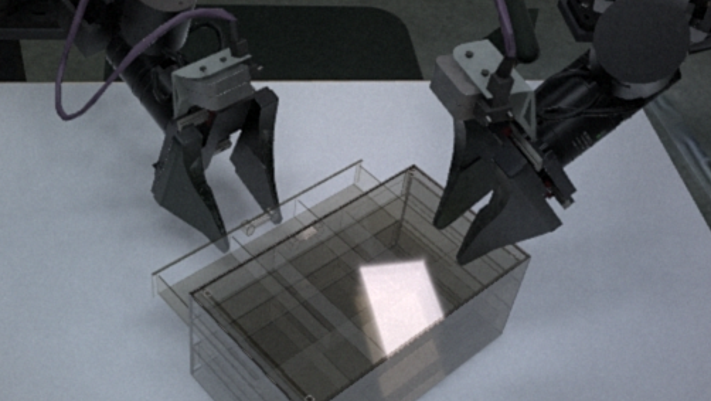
estimated depth of the spot at pixel 633,254 = 89.5 cm
more remote of the spot at pixel 111,299 and the smoky clear drawer box at pixel 293,353 = the spot at pixel 111,299
Distance (the smoky clear drawer box at pixel 293,353, the spot at pixel 111,299) = 22.1 cm
which nearer the spot at pixel 77,369 or the spot at pixel 143,119 = the spot at pixel 77,369
sensor-to-spot at pixel 451,187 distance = 70.2 cm
the spot at pixel 451,187 → the spot at pixel 633,254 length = 28.2 cm
3D dist the spot at pixel 143,119 to the spot at pixel 265,114 = 21.7 cm
